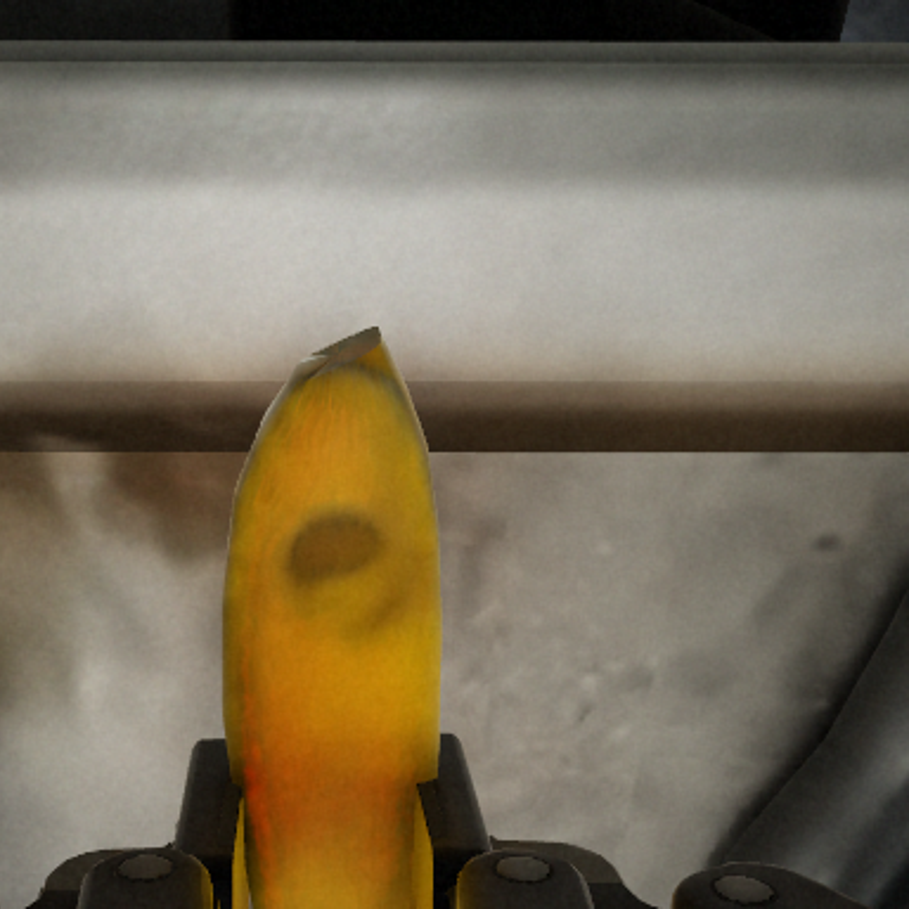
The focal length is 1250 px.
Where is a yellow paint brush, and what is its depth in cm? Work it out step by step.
Location: (323, 531)
Opposite edges: (222, 617), (442, 617)
Size in the image = 442 - 222 = 220 px
Actual size ≈ 2.3 cm
Distance from the camera = focal length × actual size / size in the image = 1250 × 2.3 / 220 = 13.1 cm
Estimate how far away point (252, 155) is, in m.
0.15
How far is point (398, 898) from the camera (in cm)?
14.6
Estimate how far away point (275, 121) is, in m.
0.15
